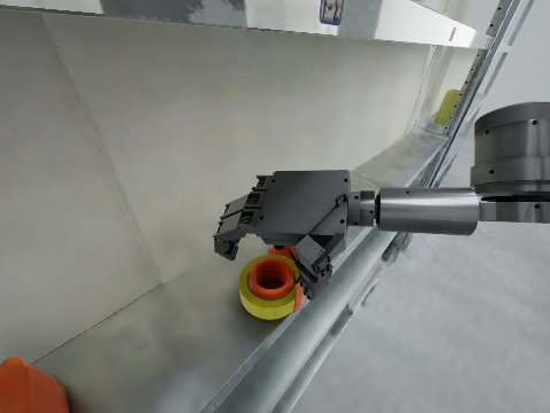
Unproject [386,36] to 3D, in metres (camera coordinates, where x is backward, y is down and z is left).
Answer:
(-0.229, -0.171, -0.115)

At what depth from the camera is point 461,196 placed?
0.702 feet

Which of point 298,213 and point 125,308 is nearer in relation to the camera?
point 298,213

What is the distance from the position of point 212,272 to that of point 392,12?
0.445 meters

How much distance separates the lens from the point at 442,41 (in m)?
0.377

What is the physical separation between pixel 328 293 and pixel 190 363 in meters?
0.616

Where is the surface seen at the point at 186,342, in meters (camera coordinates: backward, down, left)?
(-0.347, 0.194, 0.123)

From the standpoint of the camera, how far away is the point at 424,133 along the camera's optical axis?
3.697 ft

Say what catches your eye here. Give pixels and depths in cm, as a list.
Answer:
- yellow tape roll [270,309]: 34.6 cm
- orange tape dispenser [283,272]: 40.7 cm

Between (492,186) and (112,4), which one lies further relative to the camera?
(492,186)

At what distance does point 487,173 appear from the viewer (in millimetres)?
209

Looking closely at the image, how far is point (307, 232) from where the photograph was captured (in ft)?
0.823

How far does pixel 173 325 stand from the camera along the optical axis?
14.45 inches

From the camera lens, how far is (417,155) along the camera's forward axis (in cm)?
90.3

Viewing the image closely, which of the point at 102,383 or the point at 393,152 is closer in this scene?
the point at 102,383

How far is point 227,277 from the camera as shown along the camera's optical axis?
0.436 meters

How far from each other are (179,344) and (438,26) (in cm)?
59.5

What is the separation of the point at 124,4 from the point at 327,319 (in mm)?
845
